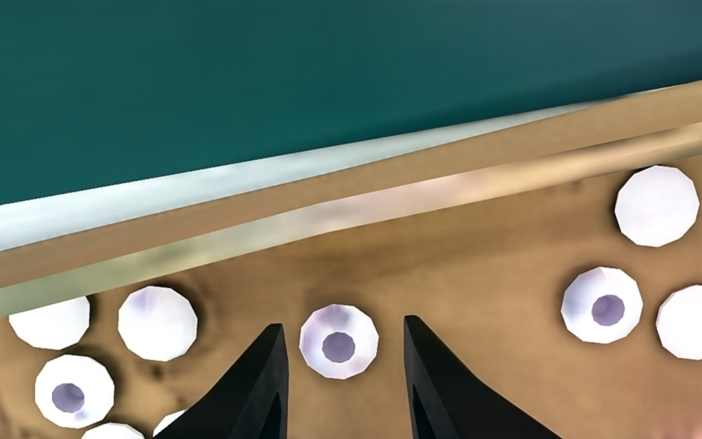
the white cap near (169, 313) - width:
2cm
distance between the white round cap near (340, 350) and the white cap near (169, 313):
4cm
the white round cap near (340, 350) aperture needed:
2cm
